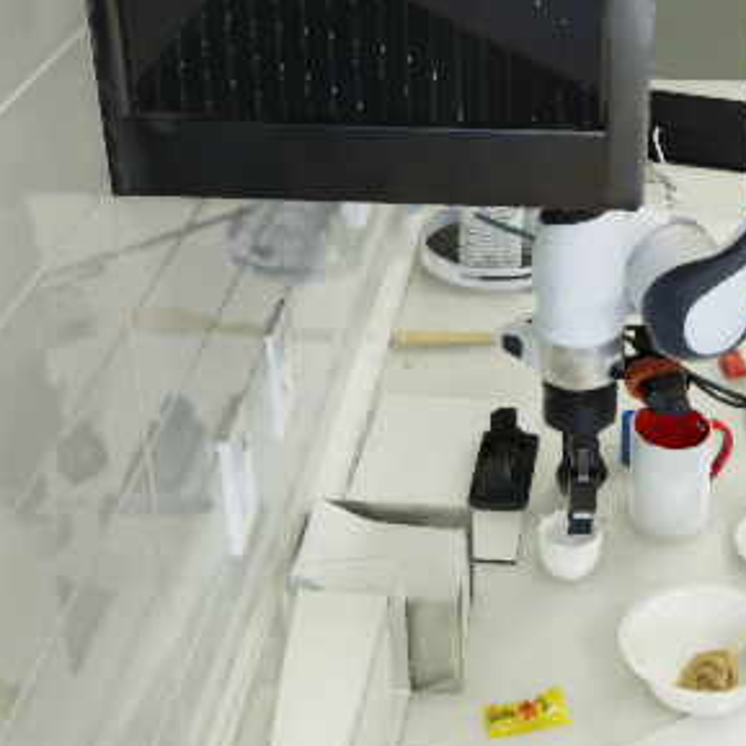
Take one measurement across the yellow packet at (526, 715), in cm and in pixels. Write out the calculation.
Real span ≈ 7.4 cm
Opposite edges: (485, 728), (562, 704)
Apparent span = √((562 - 485)² + (728 - 704)²) = 81 px
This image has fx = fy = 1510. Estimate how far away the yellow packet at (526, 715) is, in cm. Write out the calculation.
Depth = focal length × real span / apparent span = 1510 × 7.4 / 81 = 138.0 cm
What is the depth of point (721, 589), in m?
1.457
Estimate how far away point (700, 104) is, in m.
2.660
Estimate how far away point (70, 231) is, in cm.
88.2
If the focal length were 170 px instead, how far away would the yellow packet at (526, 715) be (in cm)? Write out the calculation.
Depth = focal length × real span / apparent span = 170 × 7.4 / 81 = 15.5 cm
